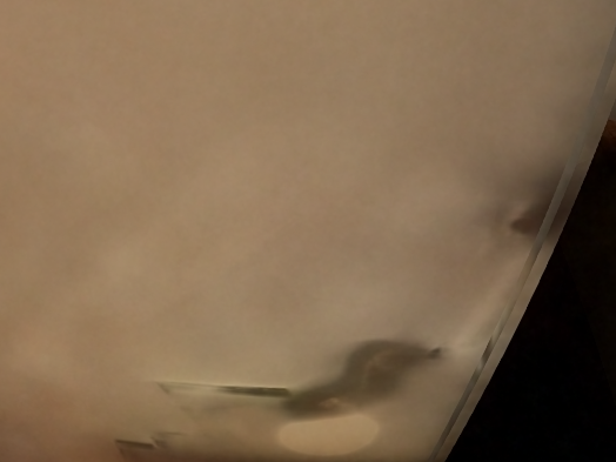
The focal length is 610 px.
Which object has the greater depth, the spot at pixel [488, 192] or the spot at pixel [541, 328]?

spot at pixel [541, 328]

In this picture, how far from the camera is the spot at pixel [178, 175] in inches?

24.4

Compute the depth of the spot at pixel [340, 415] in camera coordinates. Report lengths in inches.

36.4

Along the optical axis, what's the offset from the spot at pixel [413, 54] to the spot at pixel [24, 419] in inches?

18.4

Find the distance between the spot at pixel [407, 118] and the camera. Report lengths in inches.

22.3

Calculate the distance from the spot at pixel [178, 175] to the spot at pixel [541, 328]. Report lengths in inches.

76.9

